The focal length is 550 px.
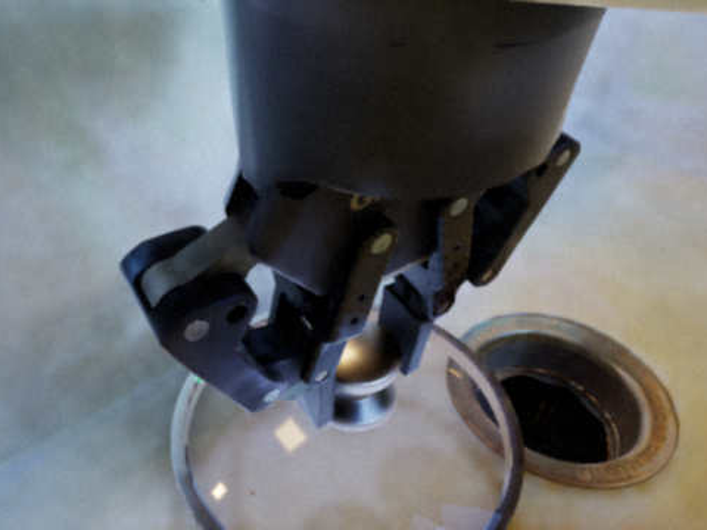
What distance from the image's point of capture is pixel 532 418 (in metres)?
0.349

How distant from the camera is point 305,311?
6.27 inches

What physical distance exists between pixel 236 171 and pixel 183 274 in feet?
0.086

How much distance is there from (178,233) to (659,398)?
0.892ft

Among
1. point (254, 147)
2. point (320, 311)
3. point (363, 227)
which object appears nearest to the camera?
point (254, 147)

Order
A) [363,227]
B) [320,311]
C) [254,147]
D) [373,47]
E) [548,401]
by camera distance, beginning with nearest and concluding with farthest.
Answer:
[373,47] → [254,147] → [363,227] → [320,311] → [548,401]

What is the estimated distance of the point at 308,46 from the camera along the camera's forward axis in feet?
0.282

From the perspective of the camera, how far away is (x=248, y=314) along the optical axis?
0.418ft

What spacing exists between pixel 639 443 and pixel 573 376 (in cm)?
7.0

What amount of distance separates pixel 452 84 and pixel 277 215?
0.155ft

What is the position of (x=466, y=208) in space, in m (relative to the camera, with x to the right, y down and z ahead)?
(0.030, -0.015, 0.148)

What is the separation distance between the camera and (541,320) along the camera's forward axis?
1.121 feet

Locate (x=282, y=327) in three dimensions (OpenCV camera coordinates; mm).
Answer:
(-23, 20, 175)

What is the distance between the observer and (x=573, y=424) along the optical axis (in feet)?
1.131

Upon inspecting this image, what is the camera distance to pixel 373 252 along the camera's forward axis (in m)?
0.135

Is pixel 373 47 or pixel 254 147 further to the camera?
pixel 254 147

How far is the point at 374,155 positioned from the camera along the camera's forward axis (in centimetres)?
9.6

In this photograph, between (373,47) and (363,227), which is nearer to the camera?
(373,47)

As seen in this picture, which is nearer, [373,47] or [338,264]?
[373,47]

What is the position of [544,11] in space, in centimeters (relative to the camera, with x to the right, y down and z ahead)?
(2.7, -3.6, 8.1)

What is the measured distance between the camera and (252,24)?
91 millimetres

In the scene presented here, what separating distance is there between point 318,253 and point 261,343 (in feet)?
0.161

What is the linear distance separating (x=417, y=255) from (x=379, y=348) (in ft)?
0.196
